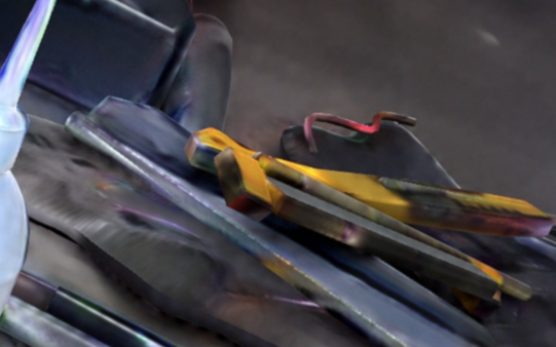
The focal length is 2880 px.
Estimate, in the real 3D scene, the distance from the yellow utility knife located at 446,215 to the point at 397,194. I need it in millimeters. Reply in plain English.

In the real scene, the yellow utility knife located at 446,215 and the point at 397,194 are separated by 18 mm, point to point.

I'd like the distance from the camera to the yellow utility knife located at 446,215. I need it in millimeters. Reply in plain English.

The camera is separated from the yellow utility knife located at 446,215 by 831 mm.

Please compare the grey pen located at 30,329 and the point at 324,4 and say which is nearer to the camera. Reply in plain English.

Of the grey pen located at 30,329 and the point at 324,4, the lower depth value goes to the grey pen located at 30,329.

what is distance of the point at 446,318 to the camera
I need it in millimeters. Reply in plain English.

The camera sees the point at 446,318 at a depth of 779 mm.

